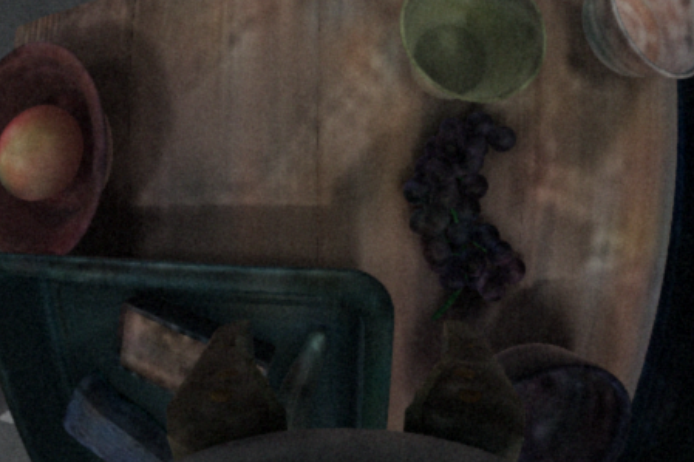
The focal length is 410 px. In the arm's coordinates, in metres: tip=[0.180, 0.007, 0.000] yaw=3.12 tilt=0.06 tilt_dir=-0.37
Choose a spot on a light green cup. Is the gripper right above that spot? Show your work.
Light green cup: pixel (487, 48)
Spot straight below the gripper: (353, 299)
Offset right in the image ≈ 0.087 m
Offset up in the image ≈ 0.161 m
Image right, in the arm's axes = (cos(yaw), sin(yaw)) = (cos(3.12), sin(3.12)) = (-1.000, 0.022)
Image up, in the arm's axes = (-sin(yaw), cos(yaw)) = (-0.022, -1.000)
Move = offset right * image right + offset up * image up = 0.087 * (-1.000, 0.022) + 0.161 * (-0.022, -1.000) = (-0.091, -0.159) m
Goal = tip + move = (0.180, 0.007) + (-0.091, -0.159) = (0.089, -0.152) m
Distance to move = sqrt((-0.091)^2 + (-0.159)^2) = 0.183 m
Lined up (within 0.02 m)? 0.183 >= 0.02, so no
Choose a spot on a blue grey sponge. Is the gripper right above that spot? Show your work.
Blue grey sponge: pixel (136, 441)
Spot straight below the gripper: (353, 299)
Offset right in the image ≈ -0.189 m
Offset up in the image ≈ -0.146 m
Image right, in the arm's axes = (cos(yaw), sin(yaw)) = (cos(3.12), sin(3.12)) = (-1.000, 0.022)
Image up, in the arm's axes = (-sin(yaw), cos(yaw)) = (-0.022, -1.000)
Move = offset right * image right + offset up * image up = -0.189 * (-1.000, 0.022) + (-0.146) * (-0.022, -1.000) = (0.192, 0.142) m
Goal = tip + move = (0.180, 0.007) + (0.192, 0.142) = (0.372, 0.149) m
Distance to move = sqrt(0.192^2 + 0.142^2) = 0.239 m
Lined up (within 0.02 m)? 0.239 >= 0.02, so no
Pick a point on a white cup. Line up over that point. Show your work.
White cup: pixel (657, 36)
Spot straight below the gripper: (353, 299)
Offset right in the image ≈ 0.243 m
Offset up in the image ≈ 0.199 m
Image right, in the arm's axes = (cos(yaw), sin(yaw)) = (cos(3.12), sin(3.12)) = (-1.000, 0.022)
Image up, in the arm's axes = (-sin(yaw), cos(yaw)) = (-0.022, -1.000)
Move = offset right * image right + offset up * image up = 0.243 * (-1.000, 0.022) + 0.199 * (-0.022, -1.000) = (-0.247, -0.194) m
Goal = tip + move = (0.180, 0.007) + (-0.247, -0.194) = (-0.067, -0.187) m
Distance to move = sqrt((-0.247)^2 + (-0.194)^2) = 0.314 m
Lined up before the move (within 0.02 m)? 0.314 >= 0.02, so no
